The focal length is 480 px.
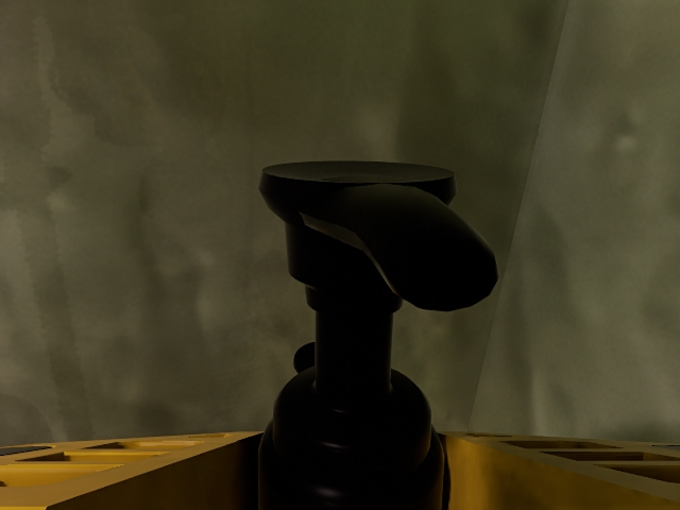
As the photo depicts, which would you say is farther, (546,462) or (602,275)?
(602,275)

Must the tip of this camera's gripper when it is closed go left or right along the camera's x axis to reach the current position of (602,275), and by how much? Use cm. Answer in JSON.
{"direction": "right", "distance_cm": 12.1}

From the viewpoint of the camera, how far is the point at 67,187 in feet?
0.60

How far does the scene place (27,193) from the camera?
0.18m

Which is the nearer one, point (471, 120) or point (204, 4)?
point (204, 4)

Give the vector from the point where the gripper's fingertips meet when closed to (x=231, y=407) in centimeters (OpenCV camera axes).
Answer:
(-5.9, 4.3, 17.0)

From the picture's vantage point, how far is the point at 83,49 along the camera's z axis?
0.17 m

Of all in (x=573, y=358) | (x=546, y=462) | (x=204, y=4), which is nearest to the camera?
(x=546, y=462)

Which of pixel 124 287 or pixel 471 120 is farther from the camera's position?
pixel 471 120

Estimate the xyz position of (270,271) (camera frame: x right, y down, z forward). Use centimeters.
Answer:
(-3.3, 0.8, 22.9)

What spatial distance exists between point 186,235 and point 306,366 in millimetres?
76

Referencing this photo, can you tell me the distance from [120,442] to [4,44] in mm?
158

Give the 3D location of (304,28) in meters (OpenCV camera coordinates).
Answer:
(-0.014, -0.090, 0.190)

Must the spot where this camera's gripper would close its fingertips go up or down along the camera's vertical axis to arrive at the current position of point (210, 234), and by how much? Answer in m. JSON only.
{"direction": "up", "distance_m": 0.046}

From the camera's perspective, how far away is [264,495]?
0.219 ft

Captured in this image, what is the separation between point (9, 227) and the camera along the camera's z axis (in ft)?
0.59

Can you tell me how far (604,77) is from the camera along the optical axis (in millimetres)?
213

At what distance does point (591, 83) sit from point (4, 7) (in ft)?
0.76

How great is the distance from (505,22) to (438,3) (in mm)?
37

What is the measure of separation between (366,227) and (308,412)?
0.04 m

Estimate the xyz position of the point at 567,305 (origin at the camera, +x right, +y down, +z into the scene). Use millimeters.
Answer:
(116, 26, 244)

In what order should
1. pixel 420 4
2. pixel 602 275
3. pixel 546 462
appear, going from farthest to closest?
pixel 602 275 > pixel 420 4 > pixel 546 462

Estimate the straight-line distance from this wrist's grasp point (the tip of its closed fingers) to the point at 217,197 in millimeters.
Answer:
146

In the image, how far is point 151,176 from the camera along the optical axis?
19.2cm

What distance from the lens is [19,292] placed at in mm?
192

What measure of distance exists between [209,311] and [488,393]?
191mm

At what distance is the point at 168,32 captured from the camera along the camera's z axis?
0.569 feet
